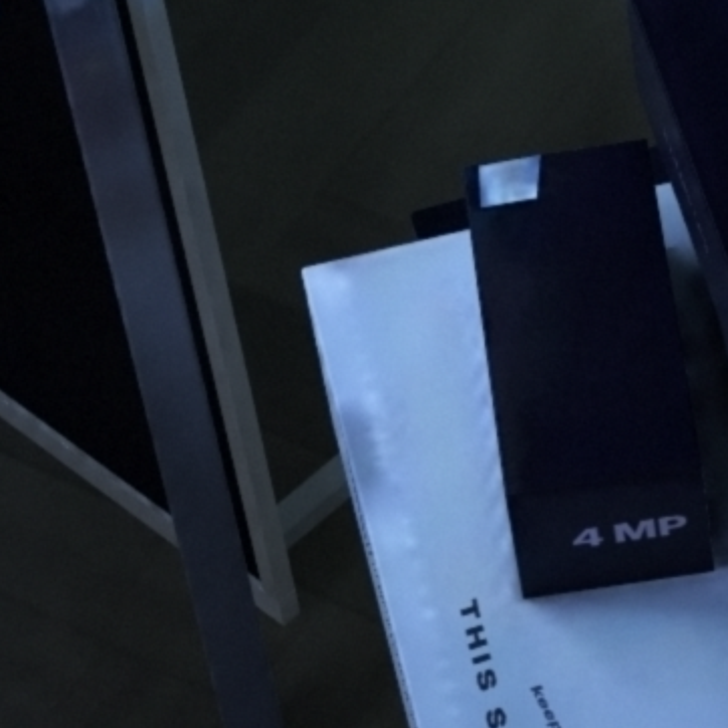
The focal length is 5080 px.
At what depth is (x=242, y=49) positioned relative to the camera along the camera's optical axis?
3.325m

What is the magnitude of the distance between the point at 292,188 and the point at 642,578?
3.245 feet

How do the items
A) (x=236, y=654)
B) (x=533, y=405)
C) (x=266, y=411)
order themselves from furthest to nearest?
(x=266, y=411) → (x=236, y=654) → (x=533, y=405)

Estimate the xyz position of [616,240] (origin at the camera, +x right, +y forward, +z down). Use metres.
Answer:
(0.115, 2.324, -0.057)

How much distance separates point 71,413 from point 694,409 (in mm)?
780

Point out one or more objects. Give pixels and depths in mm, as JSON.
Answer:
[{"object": "black box", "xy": [622, 461], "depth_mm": 2238}]

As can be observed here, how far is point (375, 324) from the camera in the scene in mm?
2411

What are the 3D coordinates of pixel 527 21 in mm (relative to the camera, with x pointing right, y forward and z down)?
(107, 3308, -223)

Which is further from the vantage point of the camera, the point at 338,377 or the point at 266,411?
the point at 266,411

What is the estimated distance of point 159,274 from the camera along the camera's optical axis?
8.595ft

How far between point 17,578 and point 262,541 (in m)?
0.186

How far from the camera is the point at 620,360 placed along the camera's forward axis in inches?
89.61

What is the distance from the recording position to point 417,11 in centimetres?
332.7

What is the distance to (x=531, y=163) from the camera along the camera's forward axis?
2362 millimetres

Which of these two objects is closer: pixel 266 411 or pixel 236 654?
pixel 236 654

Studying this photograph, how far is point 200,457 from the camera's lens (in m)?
2.729

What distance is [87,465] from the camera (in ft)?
10.105

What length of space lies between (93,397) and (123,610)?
0.129m
